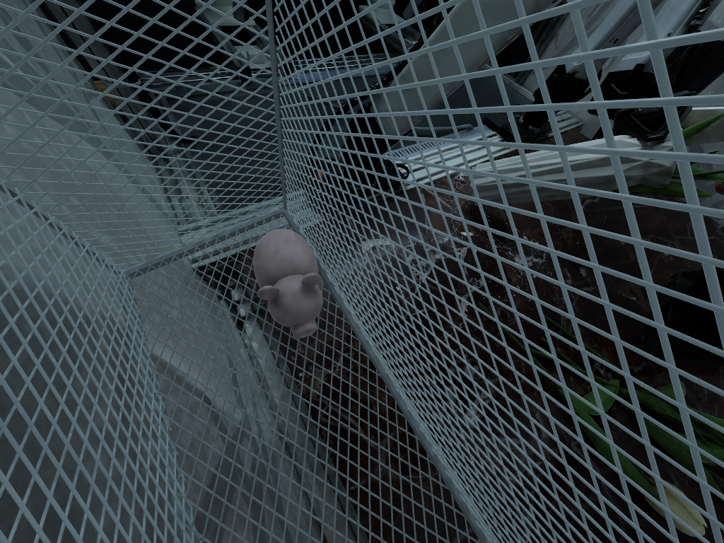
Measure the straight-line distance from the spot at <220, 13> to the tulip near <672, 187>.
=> Approx. 50.5 centimetres.
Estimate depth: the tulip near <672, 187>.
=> Approx. 29.3 centimetres.
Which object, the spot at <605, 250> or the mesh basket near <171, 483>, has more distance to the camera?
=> The spot at <605, 250>.
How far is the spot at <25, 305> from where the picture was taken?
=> Approx. 6.4 centimetres.
